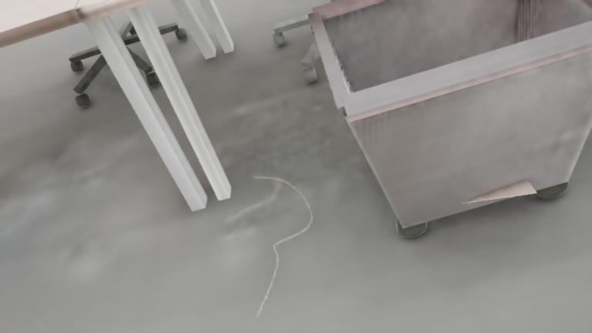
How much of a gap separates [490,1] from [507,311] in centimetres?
75.9

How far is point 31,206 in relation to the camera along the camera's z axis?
208.6 centimetres

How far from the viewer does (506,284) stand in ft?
4.34

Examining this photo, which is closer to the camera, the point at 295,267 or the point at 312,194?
the point at 295,267

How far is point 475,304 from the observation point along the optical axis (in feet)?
4.30

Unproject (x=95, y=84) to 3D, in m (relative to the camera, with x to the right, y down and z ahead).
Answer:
(-0.939, -0.384, 2.604)

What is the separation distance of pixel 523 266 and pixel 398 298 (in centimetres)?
30.9

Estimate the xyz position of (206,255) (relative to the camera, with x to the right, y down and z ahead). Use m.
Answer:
(-0.266, 0.266, 1.662)

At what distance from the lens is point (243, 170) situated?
1.88 m

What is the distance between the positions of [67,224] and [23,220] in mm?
216

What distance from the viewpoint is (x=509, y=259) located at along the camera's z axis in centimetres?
136.7

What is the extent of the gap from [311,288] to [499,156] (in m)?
0.59

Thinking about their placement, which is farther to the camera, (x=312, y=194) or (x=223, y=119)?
(x=223, y=119)

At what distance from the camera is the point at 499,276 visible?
1.34 metres

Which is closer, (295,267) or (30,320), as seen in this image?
(295,267)

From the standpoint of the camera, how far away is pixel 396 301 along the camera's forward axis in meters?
1.38

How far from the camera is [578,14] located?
113.6 centimetres

